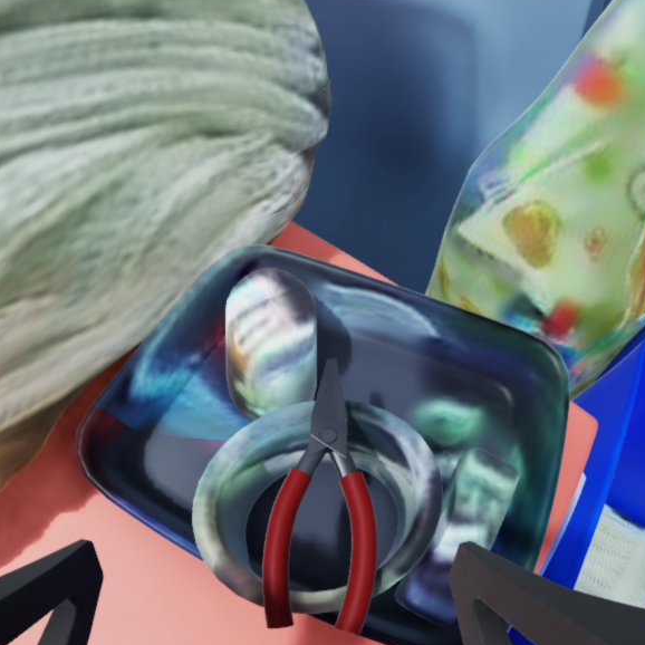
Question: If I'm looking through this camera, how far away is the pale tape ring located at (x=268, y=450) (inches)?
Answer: 6.6 inches.

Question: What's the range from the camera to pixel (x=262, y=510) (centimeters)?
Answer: 18.9 centimeters.

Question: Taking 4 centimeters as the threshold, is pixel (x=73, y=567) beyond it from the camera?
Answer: Yes.

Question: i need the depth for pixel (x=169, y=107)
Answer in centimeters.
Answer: 16.6 centimeters.

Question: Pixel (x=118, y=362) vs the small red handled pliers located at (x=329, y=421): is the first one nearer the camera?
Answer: No.

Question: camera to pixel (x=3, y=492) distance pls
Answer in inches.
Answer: 6.9 inches.

